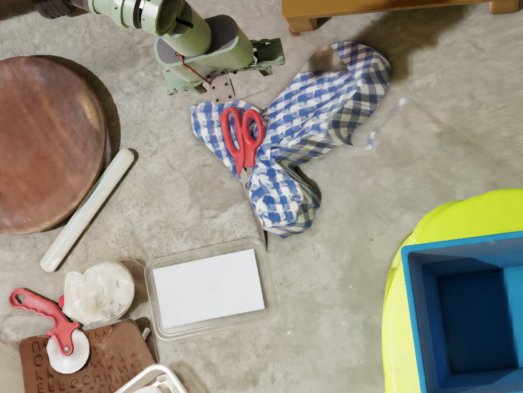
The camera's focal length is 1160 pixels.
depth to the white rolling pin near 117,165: 1.80 m
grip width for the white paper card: 0.09 m
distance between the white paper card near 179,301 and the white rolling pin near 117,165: 0.23 m
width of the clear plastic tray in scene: 0.13 m
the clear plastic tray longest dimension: 0.19 m
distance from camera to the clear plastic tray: 1.73 m
